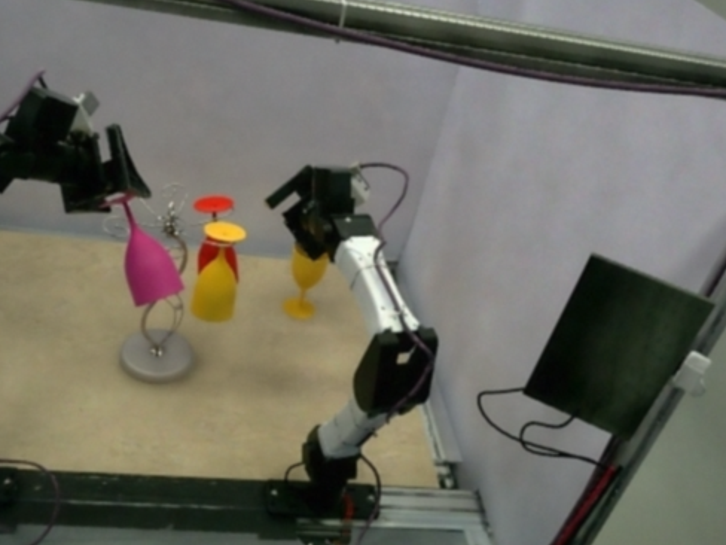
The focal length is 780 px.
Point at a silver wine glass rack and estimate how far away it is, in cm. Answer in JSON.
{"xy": [158, 367], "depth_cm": 153.1}
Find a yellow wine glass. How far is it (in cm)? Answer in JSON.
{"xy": [214, 276], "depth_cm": 140.2}
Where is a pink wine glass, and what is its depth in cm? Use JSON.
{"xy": [151, 262], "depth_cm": 118.7}
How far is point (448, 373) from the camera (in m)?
1.662
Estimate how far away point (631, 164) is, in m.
1.052
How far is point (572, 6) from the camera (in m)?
1.258
